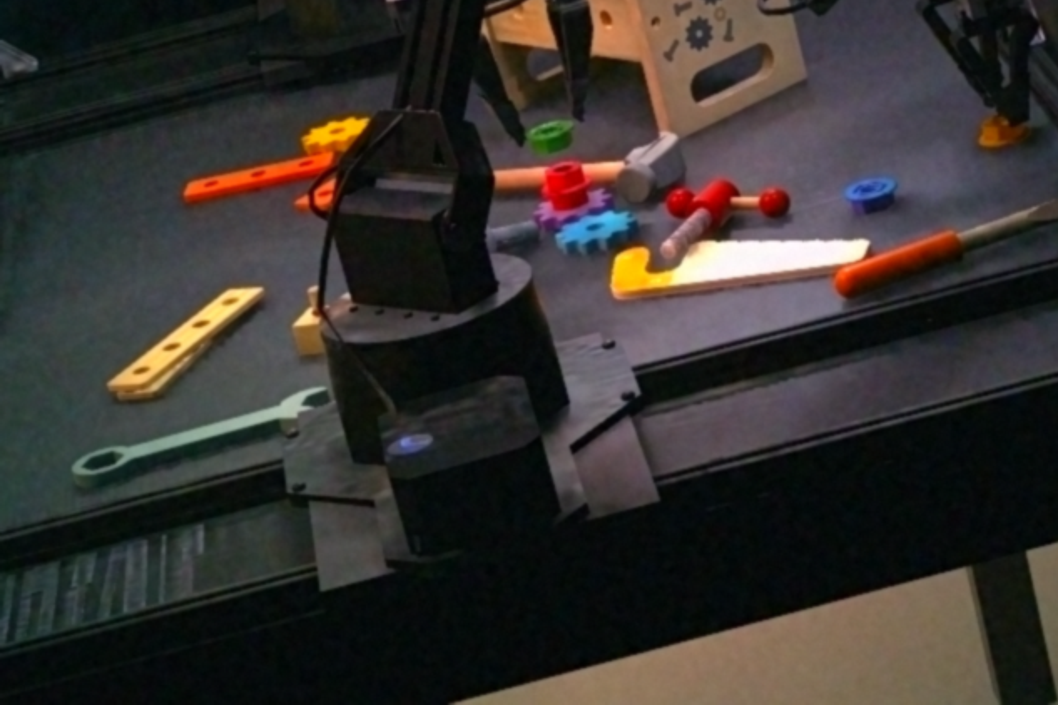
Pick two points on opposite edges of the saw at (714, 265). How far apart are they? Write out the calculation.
Real size ≈ 16.9 cm
Edge pixels: (613, 275), (870, 250)
Size in the image = sqrt((870 - 613)^2 + (275 - 250)^2) = 258 px
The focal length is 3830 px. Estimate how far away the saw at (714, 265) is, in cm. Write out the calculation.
Depth = focal length * real size / size in the image = 3830 * 16.9 / 258 = 250.9 cm
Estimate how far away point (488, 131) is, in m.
2.771
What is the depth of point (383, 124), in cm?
213.9
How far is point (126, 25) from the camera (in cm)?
318.0
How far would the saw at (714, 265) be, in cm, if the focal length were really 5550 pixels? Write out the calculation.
Depth = focal length * real size / size in the image = 5550 * 16.9 / 258 = 363.5 cm
